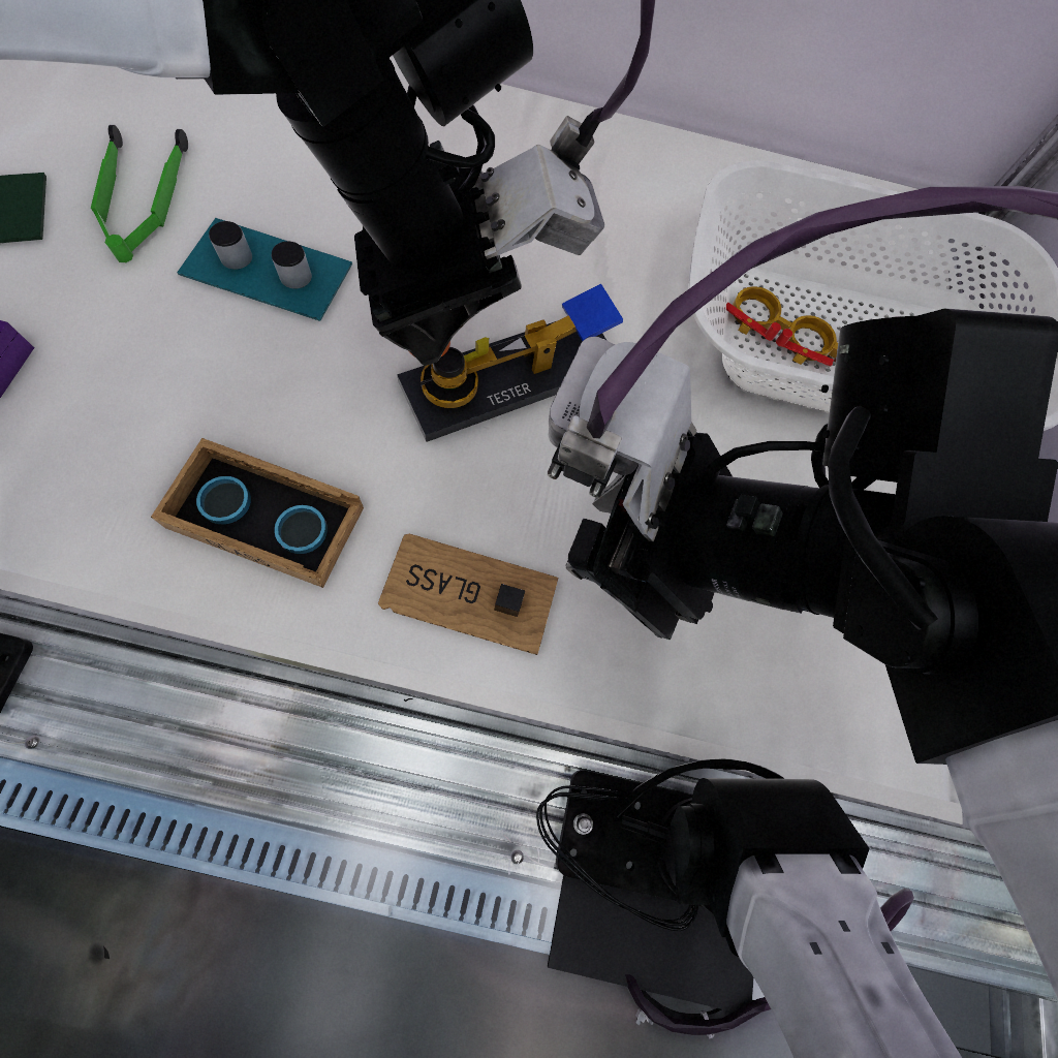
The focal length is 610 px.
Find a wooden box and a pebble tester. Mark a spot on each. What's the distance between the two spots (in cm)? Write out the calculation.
Wooden box: at (212, 463), depth ≈ 51.7 cm
Pebble tester: at (472, 381), depth ≈ 54.0 cm
Difference in the image plane ≈ 23.2 cm
Depth difference = 54.0 - 51.7 = 2.3 cm
Distance = √(difference in the image plane² + depth difference²) = √(23.2² + 2.3²) = 23.3 cm
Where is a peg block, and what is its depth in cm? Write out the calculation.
Location: (299, 280)
Edge pixels: (196, 245), (336, 291)
Size in pixels = √((336 - 196)² + (291 - 245)²) = 147 px
True size ≈ 14.6 cm
Distance from the camera = focal length × true size / size in pixels = 610 × 14.6 / 147 = 60.6 cm
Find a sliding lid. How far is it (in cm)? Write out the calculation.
Location: (473, 594)
Edge pixels: (390, 569), (548, 616)
Size in pixels = √((548 - 390)² + (616 - 569)²) = 165 px
True size ≈ 13.5 cm
Distance from the camera = focal length × true size / size in pixels = 610 × 13.5 / 165 = 49.9 cm
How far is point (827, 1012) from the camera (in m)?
0.24
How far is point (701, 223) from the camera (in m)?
0.54
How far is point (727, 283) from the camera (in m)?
0.18
